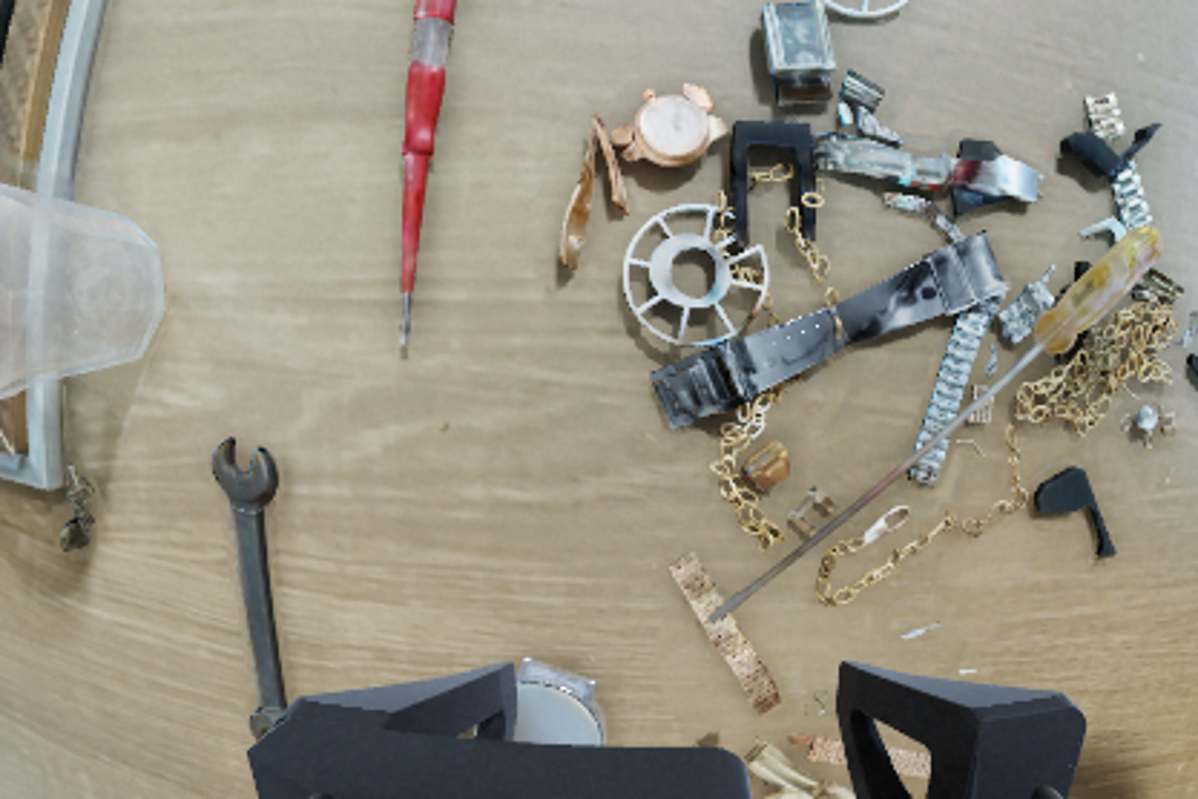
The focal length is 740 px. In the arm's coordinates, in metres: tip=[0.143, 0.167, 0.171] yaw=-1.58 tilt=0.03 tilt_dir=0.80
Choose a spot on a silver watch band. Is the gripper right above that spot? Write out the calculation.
Silver watch band: at (966, 280)
Going straight down, the gripper lands at: (679, 586)
Offset right in the image ≈ 0.093 m
Offset up in the image ≈ 0.103 m
Image right, in the arm's axes = (cos(yaw), sin(yaw)) = (cos(-1.58), sin(-1.58)) = (-0.009, -1.000)
Image up, in the arm's axes = (-sin(yaw), cos(yaw)) = (1.000, -0.009)
Move = offset right * image right + offset up * image up = 0.093 * (-0.009, -1.000) + 0.103 * (1.000, -0.009) = (0.102, -0.094) m
Goal = tip + move = (0.143, 0.167) + (0.102, -0.094) = (0.245, 0.073) m
Length of the move = sqrt(0.102^2 + (-0.094)^2) = 0.139 m
Lined up (within 0.02 m)? 0.139 >= 0.02, so no
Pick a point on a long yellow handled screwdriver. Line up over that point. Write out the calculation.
Long yellow handled screwdriver: at (1107, 271)
Going straight down, the gripper lands at: (679, 586)
Offset right in the image ≈ 0.141 m
Offset up in the image ≈ 0.106 m
Image right, in the arm's axes = (cos(yaw), sin(yaw)) = (cos(-1.58), sin(-1.58)) = (-0.009, -1.000)
Image up, in the arm's axes = (-sin(yaw), cos(yaw)) = (1.000, -0.009)
Move = offset right * image right + offset up * image up = 0.141 * (-0.009, -1.000) + 0.106 * (1.000, -0.009) = (0.105, -0.142) m
Goal = tip + move = (0.143, 0.167) + (0.105, -0.142) = (0.248, 0.025) m
Length of the move = sqrt(0.105^2 + (-0.142)^2) = 0.177 m
Lined up already (within 0.02 m)? 0.177 >= 0.02, so no
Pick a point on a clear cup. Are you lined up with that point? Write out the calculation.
Clear cup: at (44, 294)
Going straight down, the gripper lands at: (679, 586)
Offset right in the image ≈ -0.188 m
Offset up in the image ≈ 0.102 m
Image right, in the arm's axes = (cos(yaw), sin(yaw)) = (cos(-1.58), sin(-1.58)) = (-0.009, -1.000)
Image up, in the arm's axes = (-sin(yaw), cos(yaw)) = (1.000, -0.009)
Move = offset right * image right + offset up * image up = -0.188 * (-0.009, -1.000) + 0.102 * (1.000, -0.009) = (0.104, 0.187) m
Goal = tip + move = (0.143, 0.167) + (0.104, 0.187) = (0.247, 0.354) m
Length of the move = sqrt(0.104^2 + 0.187^2) = 0.214 m
Lined up (within 0.02 m)? 0.214 >= 0.02, so no
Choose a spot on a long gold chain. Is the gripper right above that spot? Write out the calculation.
Long gold chain: at (1156, 311)
Going straight down, the gripper lands at: (679, 586)
Offset right in the image ≈ 0.171 m
Offset up in the image ≈ 0.095 m
Image right, in the arm's axes = (cos(yaw), sin(yaw)) = (cos(-1.58), sin(-1.58)) = (-0.009, -1.000)
Image up, in the arm's axes = (-sin(yaw), cos(yaw)) = (1.000, -0.009)
Move = offset right * image right + offset up * image up = 0.171 * (-0.009, -1.000) + 0.095 * (1.000, -0.009) = (0.093, -0.172) m
Goal = tip + move = (0.143, 0.167) + (0.093, -0.172) = (0.236, -0.005) m
Length of the move = sqrt(0.093^2 + (-0.172)^2) = 0.196 m
Lined up (within 0.02 m)? 0.196 >= 0.02, so no
